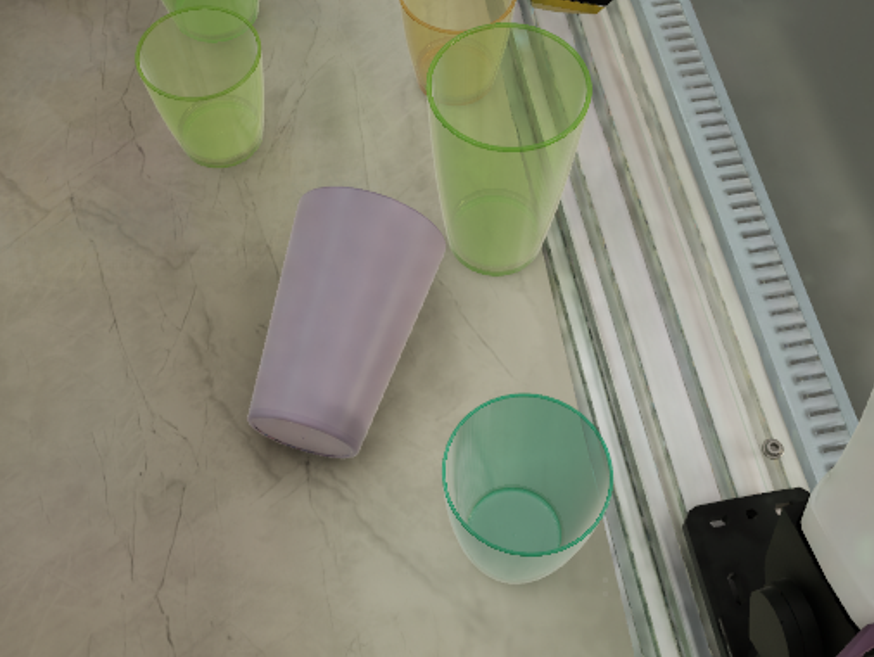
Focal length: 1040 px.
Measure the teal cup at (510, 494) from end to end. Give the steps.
Real size ≈ 8.3 cm
Edges: (459, 546), (587, 418)
Size in the image = √((587 − 459)² + (546 − 418)²) = 181 px
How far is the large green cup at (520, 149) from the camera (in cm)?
54.2
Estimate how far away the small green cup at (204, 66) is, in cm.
62.1
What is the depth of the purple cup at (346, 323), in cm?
55.3
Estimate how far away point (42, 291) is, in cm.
62.4
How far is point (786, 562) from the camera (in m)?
0.41
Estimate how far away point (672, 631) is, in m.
0.55
